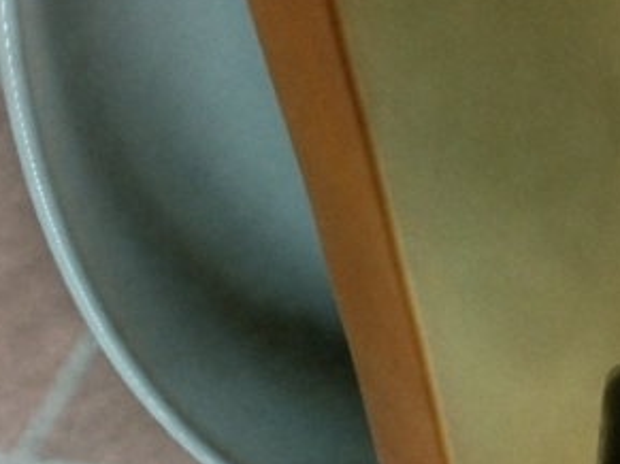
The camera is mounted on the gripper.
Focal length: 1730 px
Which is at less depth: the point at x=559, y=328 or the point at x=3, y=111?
The point at x=559, y=328.
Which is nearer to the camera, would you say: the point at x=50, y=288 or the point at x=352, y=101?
The point at x=352, y=101.
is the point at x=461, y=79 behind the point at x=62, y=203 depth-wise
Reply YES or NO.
NO.
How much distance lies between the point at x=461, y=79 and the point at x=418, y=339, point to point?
Approx. 2.1 cm.
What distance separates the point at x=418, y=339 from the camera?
Approx. 12.2 cm.
